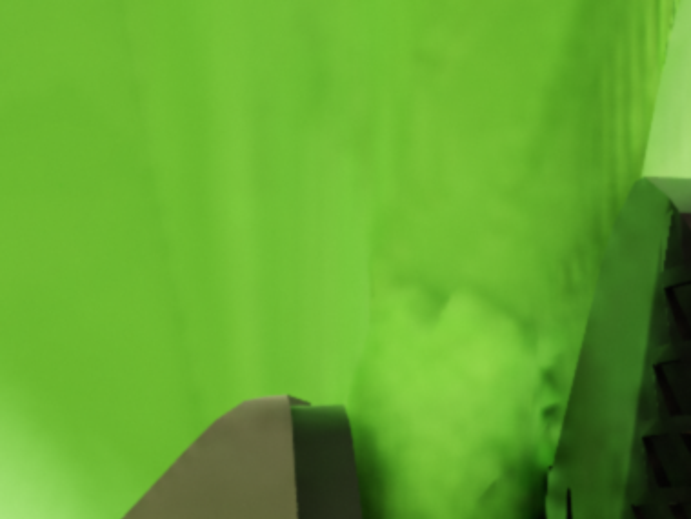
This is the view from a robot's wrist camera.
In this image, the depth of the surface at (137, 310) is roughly 14.3 centimeters.
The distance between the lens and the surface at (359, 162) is 8.9 centimeters.
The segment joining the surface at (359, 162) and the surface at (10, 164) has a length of 6.7 centimeters.
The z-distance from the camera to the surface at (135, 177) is 13.6 centimeters.
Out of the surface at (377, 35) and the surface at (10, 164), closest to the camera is the surface at (377, 35).
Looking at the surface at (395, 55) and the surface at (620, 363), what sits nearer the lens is the surface at (620, 363).
